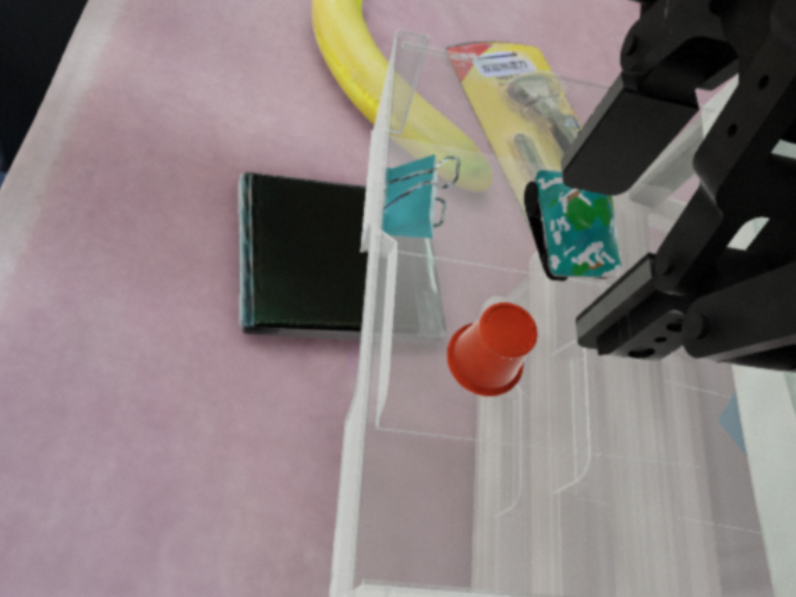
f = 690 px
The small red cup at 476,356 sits 25 centimetres from the camera.
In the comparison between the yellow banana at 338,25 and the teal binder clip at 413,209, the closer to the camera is the teal binder clip.
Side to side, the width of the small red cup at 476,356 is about 4 centimetres.
